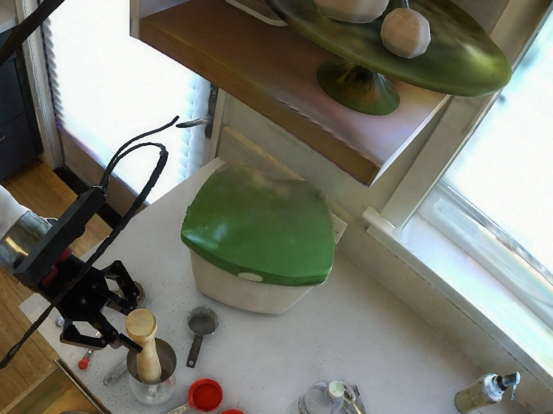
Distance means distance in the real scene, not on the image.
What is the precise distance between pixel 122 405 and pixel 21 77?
156.9cm

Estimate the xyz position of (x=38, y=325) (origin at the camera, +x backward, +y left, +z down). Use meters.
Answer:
(-0.373, 0.230, 0.112)

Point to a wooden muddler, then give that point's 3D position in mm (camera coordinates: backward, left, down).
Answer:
[138,330], at (-504, 167, 150)

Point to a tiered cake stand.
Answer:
[451, 60]

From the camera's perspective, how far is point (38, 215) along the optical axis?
1943mm

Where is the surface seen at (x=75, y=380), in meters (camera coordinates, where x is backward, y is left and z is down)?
(-0.790, 0.408, 0.353)

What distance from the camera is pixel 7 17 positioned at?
1.439m

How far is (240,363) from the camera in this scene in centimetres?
83.3

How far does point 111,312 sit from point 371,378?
1.843 feet

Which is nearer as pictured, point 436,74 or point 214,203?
point 436,74

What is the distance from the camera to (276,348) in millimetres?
870

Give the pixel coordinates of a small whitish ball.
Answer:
(399, 30)

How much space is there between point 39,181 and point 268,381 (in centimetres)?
180.0

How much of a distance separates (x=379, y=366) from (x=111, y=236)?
26.98 inches

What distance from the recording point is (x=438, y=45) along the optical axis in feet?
1.485

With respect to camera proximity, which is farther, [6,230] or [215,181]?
[215,181]

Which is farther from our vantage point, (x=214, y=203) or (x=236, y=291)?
(x=236, y=291)

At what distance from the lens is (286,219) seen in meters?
0.779

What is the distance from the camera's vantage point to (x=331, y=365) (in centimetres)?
87.5

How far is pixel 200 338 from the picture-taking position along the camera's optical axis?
31.96 inches
